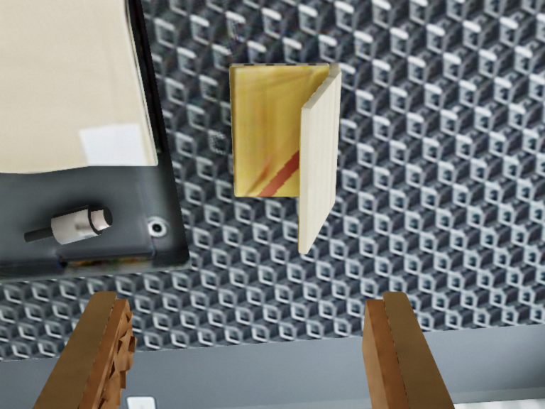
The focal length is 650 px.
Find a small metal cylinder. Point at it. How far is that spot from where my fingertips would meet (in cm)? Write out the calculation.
Where the fingertips would meet: pixel (250, 322), depth ≈ 12.0 cm
Small metal cylinder: pixel (92, 224), depth ≈ 18.7 cm
Forward = object depth − fingertip depth = 18.7 − 12.0 = 6.7 cm
Right of the fingertips ≈ -4.8 cm
Down from the fingertips ≈ -1.6 cm
Total distance = √(forward² + right² + down²) = √(6.7² + (-4.8)² + (-1.6)²) = 8.4 cm
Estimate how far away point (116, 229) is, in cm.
19.8
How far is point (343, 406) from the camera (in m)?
0.282
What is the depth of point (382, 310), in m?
0.113
